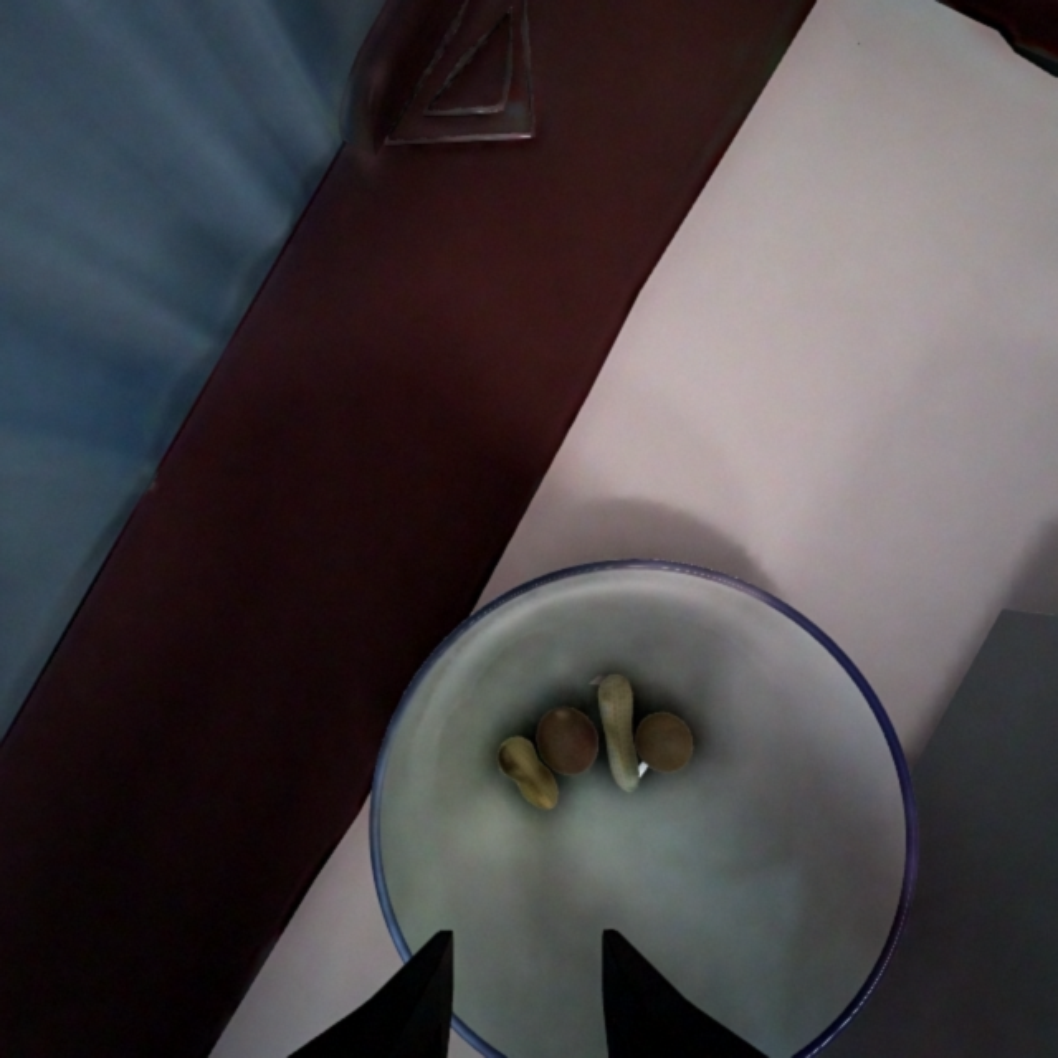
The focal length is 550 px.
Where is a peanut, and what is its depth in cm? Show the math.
Pixel: (620, 733)
Edge pixels: (613, 674), (623, 789)
Apparent size = √((623 − 613)² + (789 − 674)²) = 115 px
Actual size ≈ 4.0 cm
Depth = focal length × actual size / apparent size = 550 × 4.0 / 115 = 19.1 cm
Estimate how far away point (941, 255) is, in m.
0.21
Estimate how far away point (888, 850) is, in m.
0.14
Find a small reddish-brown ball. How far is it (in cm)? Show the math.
Pixel: (569, 733)
Edge pixels: (567, 707), (567, 775)
Apparent size = 775 − 707 = 68 px
Actual size ≈ 2.2 cm
Depth = focal length × actual size / apparent size = 550 × 2.2 / 68 = 17.8 cm
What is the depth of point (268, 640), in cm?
22.1
